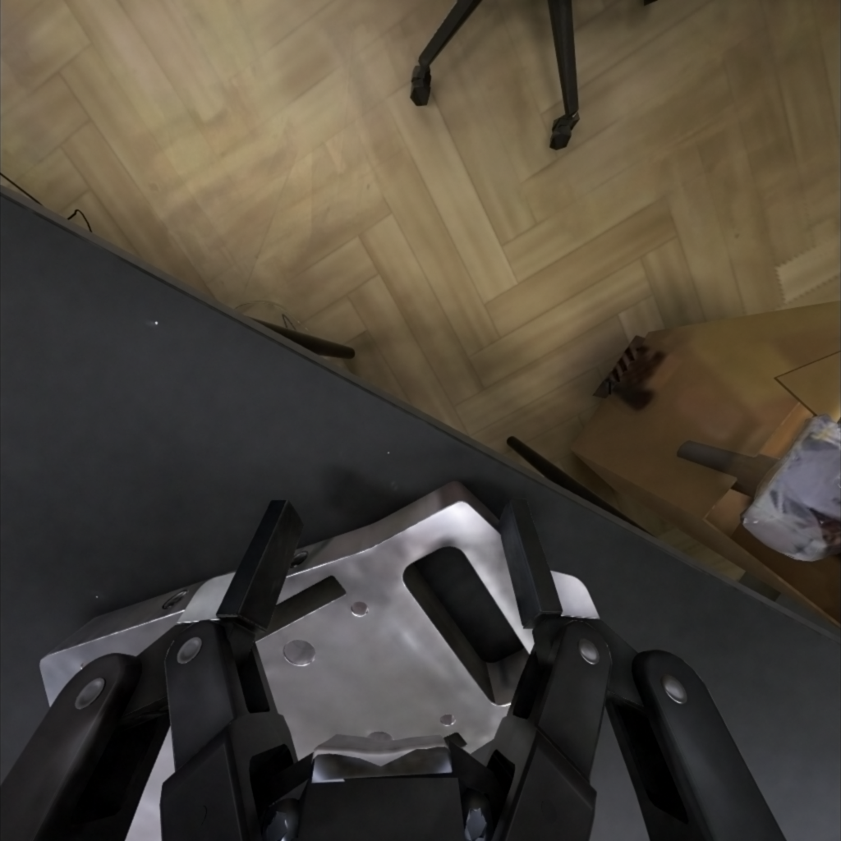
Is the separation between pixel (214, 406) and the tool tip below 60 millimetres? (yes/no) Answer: No.
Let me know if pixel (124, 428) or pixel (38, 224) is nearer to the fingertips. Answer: Pixel (124, 428).
